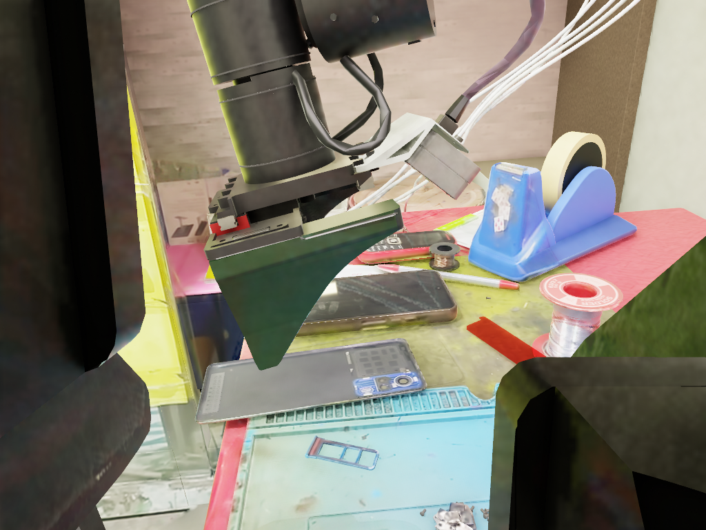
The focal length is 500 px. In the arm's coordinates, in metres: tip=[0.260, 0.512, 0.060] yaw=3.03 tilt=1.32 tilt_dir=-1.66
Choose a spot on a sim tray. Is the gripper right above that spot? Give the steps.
Sim tray: at (314, 454)
Going straight down, the gripper lands: below the image
Offset right in the image ≈ -0.031 m
Offset up in the image ≈ 0.133 m
Image right, in the arm's axes = (cos(yaw), sin(yaw)) = (cos(3.03), sin(3.03)) = (-0.994, 0.111)
Image up, in the arm's axes = (-sin(yaw), cos(yaw)) = (-0.111, -0.994)
Move = offset right × image right + offset up × image up = -0.031 × (-0.994, 0.111) + 0.133 × (-0.111, -0.994) = (0.016, -0.136) m
New position = tip + move = (0.260, 0.512) + (0.016, -0.136) = (0.276, 0.376) m
Distance to move = √(0.016² + (-0.136)²) = 0.137 m
Lined up (within 0.02 m)? 0.137 ≥ 0.02, so no
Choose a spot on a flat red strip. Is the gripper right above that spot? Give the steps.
Flat red strip: at (507, 348)
Going straight down, the gripper lands: below the image
Offset right in the image ≈ 0.111 m
Offset up in the image ≈ 0.234 m
Image right, in the arm's axes = (cos(yaw), sin(yaw)) = (cos(3.03), sin(3.03)) = (-0.994, 0.111)
Image up, in the arm's axes = (-sin(yaw), cos(yaw)) = (-0.111, -0.994)
Move = offset right × image right + offset up × image up = 0.111 × (-0.994, 0.111) + 0.234 × (-0.111, -0.994) = (-0.136, -0.220) m
New position = tip + move = (0.260, 0.512) + (-0.136, -0.220) = (0.124, 0.292) m
Distance to move = √((-0.136)² + (-0.220)²) = 0.259 m
Lined up (within 0.02 m)? 0.259 ≥ 0.02, so no
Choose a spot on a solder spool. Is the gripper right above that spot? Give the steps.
Solder spool: at (587, 301)
Going straight down, the gripper lands: below the image
Offset right in the image ≈ 0.153 m
Offset up in the image ≈ 0.209 m
Image right, in the arm's axes = (cos(yaw), sin(yaw)) = (cos(3.03), sin(3.03)) = (-0.994, 0.111)
Image up, in the arm's axes = (-sin(yaw), cos(yaw)) = (-0.111, -0.994)
Move = offset right × image right + offset up × image up = 0.153 × (-0.994, 0.111) + 0.209 × (-0.111, -0.994) = (-0.175, -0.191) m
New position = tip + move = (0.260, 0.512) + (-0.175, -0.191) = (0.085, 0.321) m
Distance to move = √((-0.175)² + (-0.191)²) = 0.259 m
Lined up (within 0.02 m)? 0.259 ≥ 0.02, so no
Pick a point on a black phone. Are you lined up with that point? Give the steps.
Black phone: at (371, 307)
Going straight down, the gripper lands: below the image
Offset right in the image ≈ 0.008 m
Offset up in the image ≈ 0.286 m
Image right, in the arm's axes = (cos(yaw), sin(yaw)) = (cos(3.03), sin(3.03)) = (-0.994, 0.111)
Image up, in the arm's axes = (-sin(yaw), cos(yaw)) = (-0.111, -0.994)
Move = offset right × image right + offset up × image up = 0.008 × (-0.994, 0.111) + 0.286 × (-0.111, -0.994) = (-0.040, -0.283) m
New position = tip + move = (0.260, 0.512) + (-0.040, -0.283) = (0.220, 0.229) m
Distance to move = √((-0.040)² + (-0.283)²) = 0.286 m
Lined up (within 0.02 m)? 0.286 ≥ 0.02, so no
